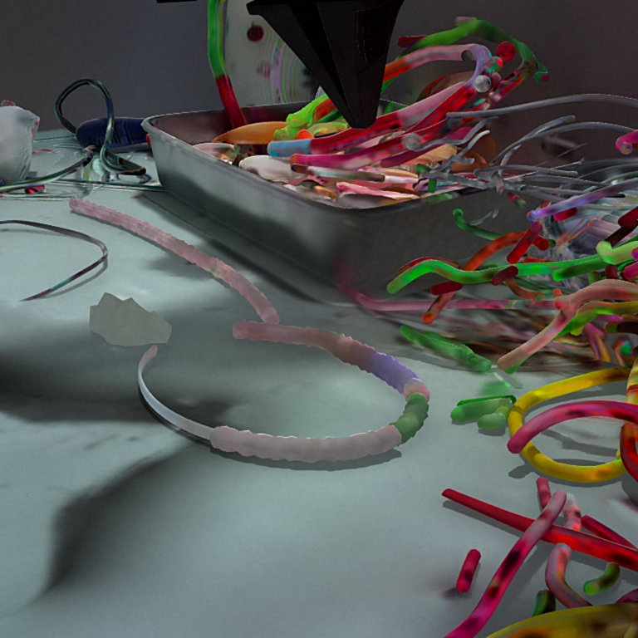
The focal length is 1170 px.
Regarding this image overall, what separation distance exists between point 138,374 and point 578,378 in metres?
0.171

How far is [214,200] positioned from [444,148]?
0.145m

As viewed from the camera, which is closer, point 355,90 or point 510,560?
point 510,560

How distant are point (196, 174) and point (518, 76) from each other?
7.56 inches

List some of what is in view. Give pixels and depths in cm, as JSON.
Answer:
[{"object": "long curved tube", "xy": [483, 80], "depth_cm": 62.3}, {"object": "curved pink rod", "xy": [547, 421], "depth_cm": 39.6}, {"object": "orange shell", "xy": [262, 130], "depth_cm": 73.1}, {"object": "long pink strip", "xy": [233, 281], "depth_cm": 56.1}]

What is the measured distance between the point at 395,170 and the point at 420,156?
0.017 metres

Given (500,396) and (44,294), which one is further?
(44,294)

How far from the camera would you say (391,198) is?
24.99 inches

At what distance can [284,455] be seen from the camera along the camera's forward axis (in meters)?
0.394

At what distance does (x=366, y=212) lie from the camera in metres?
0.538

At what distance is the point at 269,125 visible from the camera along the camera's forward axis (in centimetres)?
74.2

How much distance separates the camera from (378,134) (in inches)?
25.27

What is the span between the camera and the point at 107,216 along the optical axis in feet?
2.189

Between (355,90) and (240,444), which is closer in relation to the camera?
(240,444)

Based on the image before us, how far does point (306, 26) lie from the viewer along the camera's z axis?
540 mm

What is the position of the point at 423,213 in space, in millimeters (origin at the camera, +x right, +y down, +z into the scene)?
(51, -52, 568)

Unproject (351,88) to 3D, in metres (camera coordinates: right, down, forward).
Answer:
(0.016, -0.109, 0.553)

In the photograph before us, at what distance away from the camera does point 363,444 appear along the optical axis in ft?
1.297
